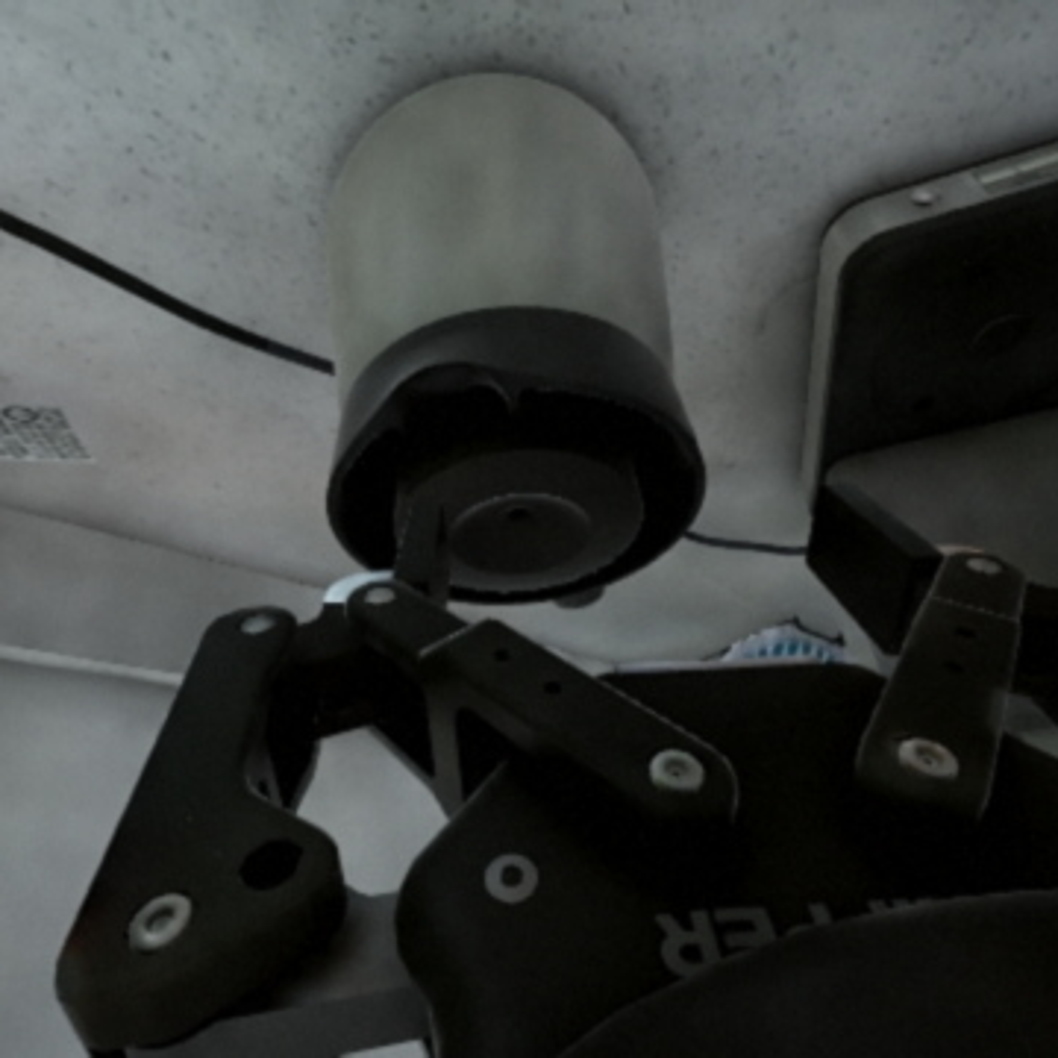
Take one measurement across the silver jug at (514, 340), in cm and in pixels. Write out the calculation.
True span: about 12.3 cm
Edge pixels: (332, 340), (672, 340)
Span in the image = 672 - 332 = 340 px
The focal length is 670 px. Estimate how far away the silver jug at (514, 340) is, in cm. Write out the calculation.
Depth = focal length * true span / span in the image = 670 * 12.3 / 340 = 24.2 cm
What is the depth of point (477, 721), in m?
0.09
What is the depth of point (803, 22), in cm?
27.0
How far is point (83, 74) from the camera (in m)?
0.27
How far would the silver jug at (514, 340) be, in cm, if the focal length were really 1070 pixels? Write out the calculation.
Depth = focal length * true span / span in the image = 1070 * 12.3 / 340 = 38.7 cm
